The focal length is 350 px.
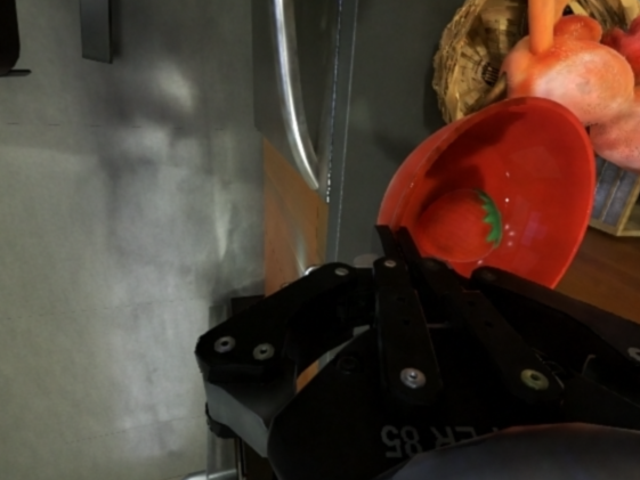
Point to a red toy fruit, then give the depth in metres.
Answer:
(468, 216), 0.186 metres

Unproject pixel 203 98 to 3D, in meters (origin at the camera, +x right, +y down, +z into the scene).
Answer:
(-0.340, -0.416, 1.046)

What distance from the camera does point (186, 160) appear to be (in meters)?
1.102

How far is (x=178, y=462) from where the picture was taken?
161.4 cm

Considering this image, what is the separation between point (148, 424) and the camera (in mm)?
1480

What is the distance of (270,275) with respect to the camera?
107.1cm

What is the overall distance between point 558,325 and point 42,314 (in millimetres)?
1466

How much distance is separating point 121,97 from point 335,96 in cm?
89.4

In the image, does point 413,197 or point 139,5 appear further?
point 139,5

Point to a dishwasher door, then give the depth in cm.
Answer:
(309,0), 40.6 cm

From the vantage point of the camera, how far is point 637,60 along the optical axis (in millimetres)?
268

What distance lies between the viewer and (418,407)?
0.067 m

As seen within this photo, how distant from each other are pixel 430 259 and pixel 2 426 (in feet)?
5.902

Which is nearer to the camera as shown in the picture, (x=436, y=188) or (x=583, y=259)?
(x=436, y=188)

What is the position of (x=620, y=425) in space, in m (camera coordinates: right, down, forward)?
(0.061, 0.037, 0.069)

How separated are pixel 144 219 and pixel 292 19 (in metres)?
0.967

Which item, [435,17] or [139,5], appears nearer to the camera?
[435,17]

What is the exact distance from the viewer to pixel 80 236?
43.65 inches

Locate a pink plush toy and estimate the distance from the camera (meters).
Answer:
[570,74], 0.257 meters

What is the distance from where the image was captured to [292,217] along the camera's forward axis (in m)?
0.703
